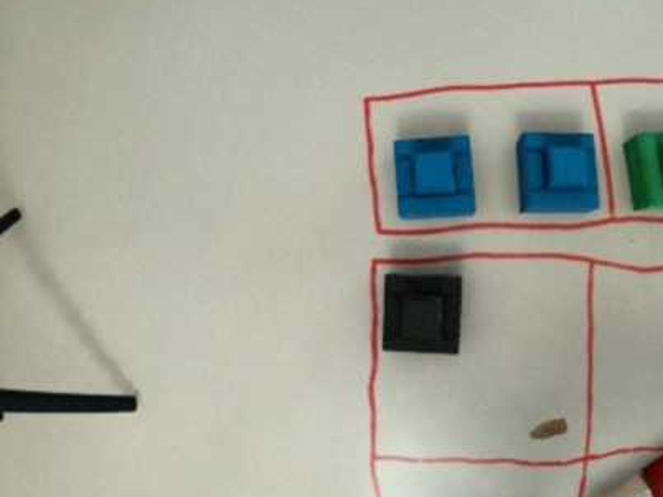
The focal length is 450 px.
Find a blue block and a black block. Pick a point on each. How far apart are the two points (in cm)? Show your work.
Blue block: pixel (558, 160), depth ≈ 15.4 cm
Black block: pixel (419, 324), depth ≈ 16.8 cm
Offset across the image ≈ 8.2 cm
Depth offset = 16.8 - 15.4 = 1.4 cm
Distance = sqrt(offset across the image^2 + depth offset^2) = sqrt(8.2^2 + 1.4^2) = 8.3 cm
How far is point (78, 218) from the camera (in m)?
0.246
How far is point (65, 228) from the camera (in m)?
0.249
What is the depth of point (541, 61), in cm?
18.1
